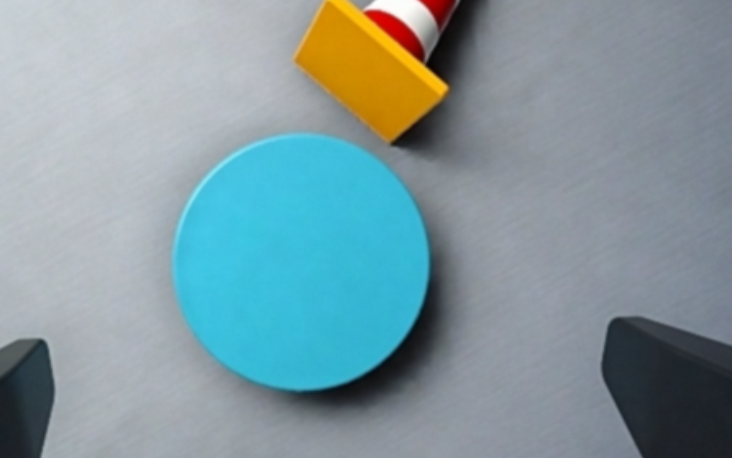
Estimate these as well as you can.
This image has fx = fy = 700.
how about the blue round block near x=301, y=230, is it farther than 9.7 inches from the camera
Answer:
nope
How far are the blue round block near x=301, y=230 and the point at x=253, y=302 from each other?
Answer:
0.7 inches
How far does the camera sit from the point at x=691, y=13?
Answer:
6.6 inches
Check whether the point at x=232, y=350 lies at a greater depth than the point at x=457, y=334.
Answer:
nope
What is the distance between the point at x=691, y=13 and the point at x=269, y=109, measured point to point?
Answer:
3.7 inches
